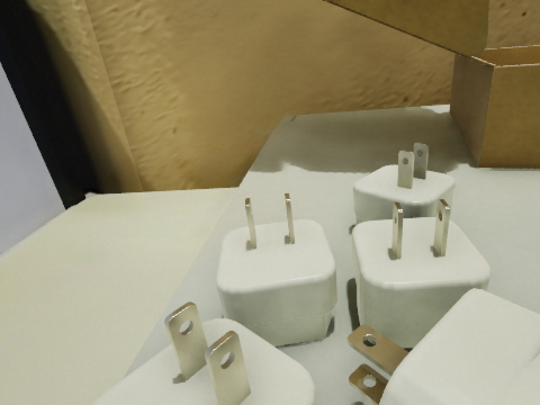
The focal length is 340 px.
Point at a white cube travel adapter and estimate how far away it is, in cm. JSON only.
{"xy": [289, 290], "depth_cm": 9.6}
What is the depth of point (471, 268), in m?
0.094
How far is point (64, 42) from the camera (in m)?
0.432
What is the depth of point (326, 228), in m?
0.167
